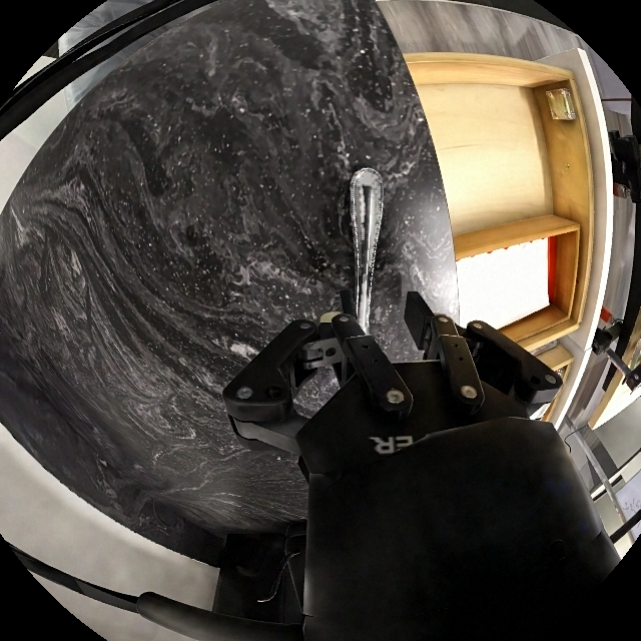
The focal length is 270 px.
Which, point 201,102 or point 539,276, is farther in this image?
point 539,276

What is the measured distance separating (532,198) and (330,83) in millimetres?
336

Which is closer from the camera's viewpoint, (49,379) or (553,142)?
(553,142)

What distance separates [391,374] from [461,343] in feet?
0.126

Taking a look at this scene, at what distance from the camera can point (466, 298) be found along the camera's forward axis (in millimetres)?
328

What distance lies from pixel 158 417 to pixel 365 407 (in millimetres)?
278

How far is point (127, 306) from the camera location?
0.182 m

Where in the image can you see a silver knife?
(362, 194)

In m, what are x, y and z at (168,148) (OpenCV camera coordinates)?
(-0.097, -0.110, 0.126)

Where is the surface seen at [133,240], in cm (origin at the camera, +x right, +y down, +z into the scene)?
(-13.7, -5.8, 15.5)

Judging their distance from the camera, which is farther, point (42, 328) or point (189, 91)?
point (42, 328)

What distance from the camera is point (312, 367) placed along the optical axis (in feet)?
0.412

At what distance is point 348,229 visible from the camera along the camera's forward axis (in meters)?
0.157

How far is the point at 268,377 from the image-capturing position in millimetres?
89

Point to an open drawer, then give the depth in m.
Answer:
[546, 159], 0.231 m

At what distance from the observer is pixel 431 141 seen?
126 mm

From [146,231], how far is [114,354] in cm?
13.8

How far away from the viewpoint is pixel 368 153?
13.3cm

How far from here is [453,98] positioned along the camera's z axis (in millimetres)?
211

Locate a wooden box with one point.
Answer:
(545, 229)
